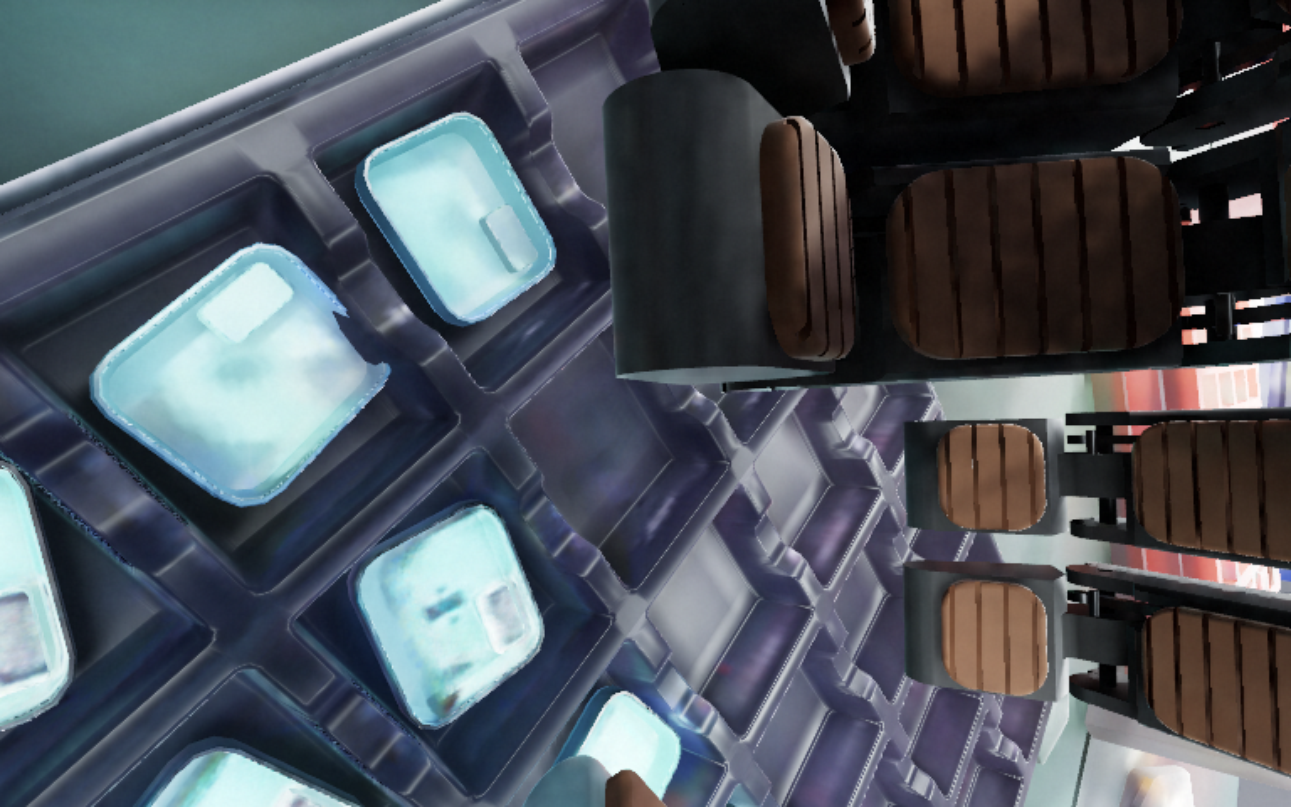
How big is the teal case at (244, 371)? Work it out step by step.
Actual size ≈ 4.5 cm
Endpoints: (159, 457), (329, 287)
Apparent size = √((329 − 159)² + (457 − 287)²) = 240 px
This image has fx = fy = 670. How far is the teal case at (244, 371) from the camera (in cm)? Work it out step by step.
Distance = focal length × actual size ÷ apparent size = 670 × 4.5 ÷ 240 = 12.6 cm
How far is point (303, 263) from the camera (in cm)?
13.8
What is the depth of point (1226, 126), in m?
0.07
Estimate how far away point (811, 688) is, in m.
0.26
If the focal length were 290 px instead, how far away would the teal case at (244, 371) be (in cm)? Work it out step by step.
Distance = focal length × actual size ÷ apparent size = 290 × 4.5 ÷ 240 = 5.4 cm
